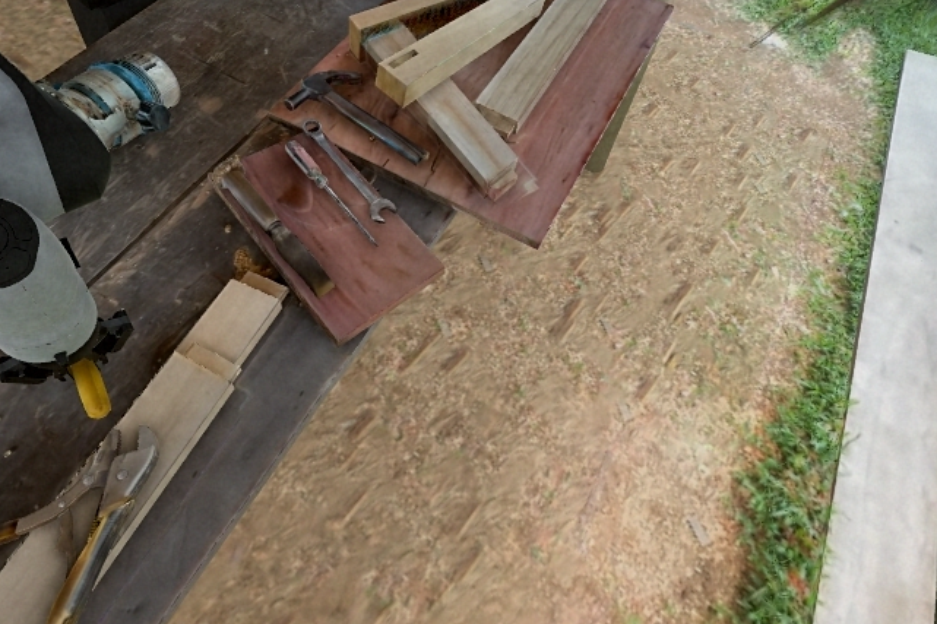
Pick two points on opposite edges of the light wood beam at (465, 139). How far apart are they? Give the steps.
Actual size: about 8.9 cm
Endpoints: (447, 156), (487, 121)
Apparent size = sqrt((487 - 447)^2 + (156 - 121)^2) = 53 px
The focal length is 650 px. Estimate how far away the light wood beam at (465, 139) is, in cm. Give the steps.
Depth = focal length * actual size / apparent size = 650 * 8.9 / 53 = 109.2 cm
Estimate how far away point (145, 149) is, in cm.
104.7
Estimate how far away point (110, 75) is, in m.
0.97
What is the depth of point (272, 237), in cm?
92.5
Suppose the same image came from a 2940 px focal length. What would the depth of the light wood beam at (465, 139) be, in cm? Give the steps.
Depth = focal length * actual size / apparent size = 2940 * 8.9 / 53 = 493.7 cm
